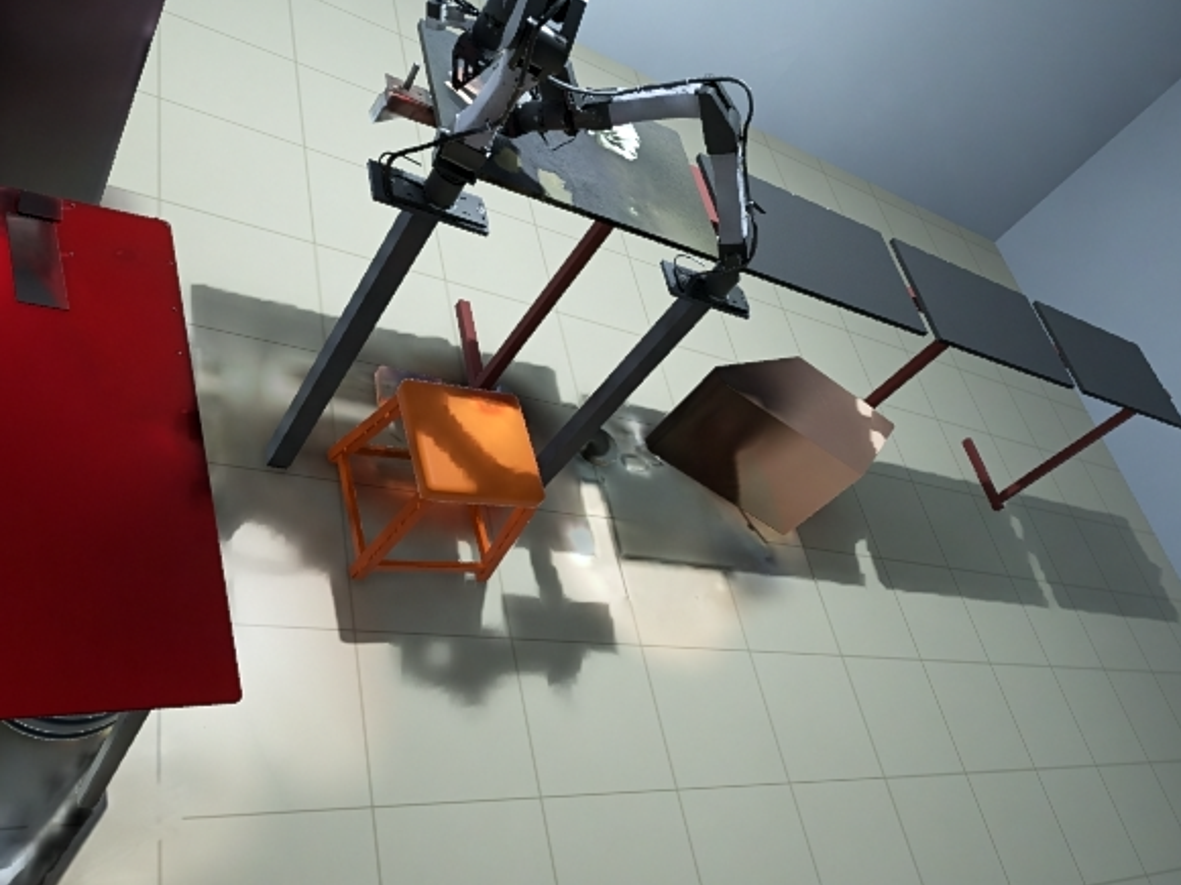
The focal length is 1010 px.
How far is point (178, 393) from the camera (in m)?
1.577
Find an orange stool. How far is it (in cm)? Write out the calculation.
Location: (471, 430)
Edges: (435, 571), (438, 382)
Apparent size = sqrt((438 - 435)^2 + (571 - 382)^2) = 189 px
True size ≈ 45.7 cm
Distance from the camera = focal length * true size / apparent size = 1010 * 45.7 / 189 = 244.2 cm
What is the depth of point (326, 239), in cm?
287.3
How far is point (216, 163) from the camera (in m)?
2.779
